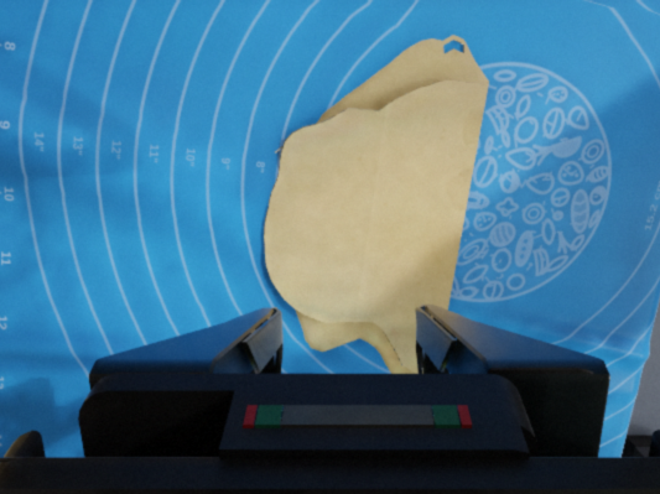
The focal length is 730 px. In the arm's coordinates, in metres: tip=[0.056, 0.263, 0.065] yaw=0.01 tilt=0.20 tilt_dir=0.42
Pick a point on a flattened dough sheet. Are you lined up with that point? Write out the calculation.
Flattened dough sheet: pixel (399, 188)
Where the gripper would land: (311, 240)
Offset right in the picture ≈ 0.034 m
Offset up in the picture ≈ 0.020 m
Picture right, in the arm's axes = (cos(yaw), sin(yaw)) = (cos(0.01), sin(0.01)) = (1.000, 0.010)
Picture up, in the arm's axes = (-sin(yaw), cos(yaw)) = (-0.010, 1.000)
Move = offset right × picture right + offset up × picture up = 0.034 × (1.000, 0.010) + 0.020 × (-0.010, 1.000) = (0.034, 0.020) m
Goal = tip + move = (0.056, 0.263) + (0.034, 0.020) = (0.090, 0.283) m
Distance to move = √(0.034² + 0.020²) = 0.039 m
Lined up (within 0.02 m)? 0.039 ≥ 0.02, so no
